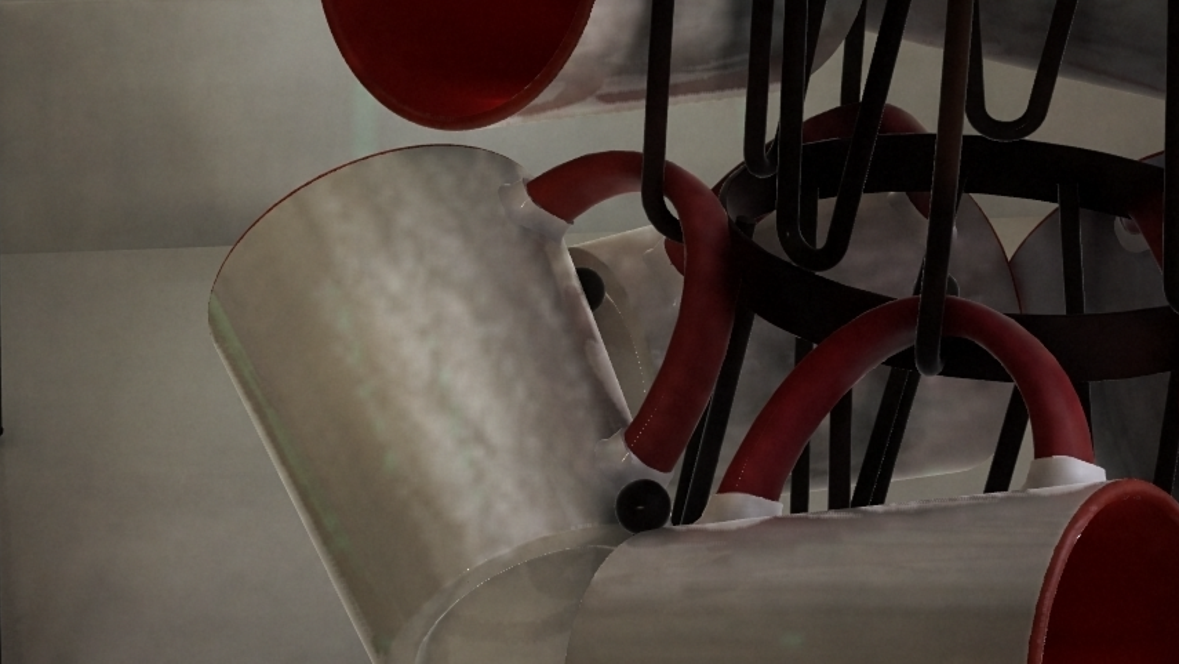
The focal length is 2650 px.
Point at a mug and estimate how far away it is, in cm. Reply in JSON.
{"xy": [435, 305], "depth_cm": 59.3}
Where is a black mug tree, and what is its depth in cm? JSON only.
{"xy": [822, 163], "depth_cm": 65.8}
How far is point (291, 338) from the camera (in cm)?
60.4
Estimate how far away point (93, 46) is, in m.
1.035
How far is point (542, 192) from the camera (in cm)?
61.7
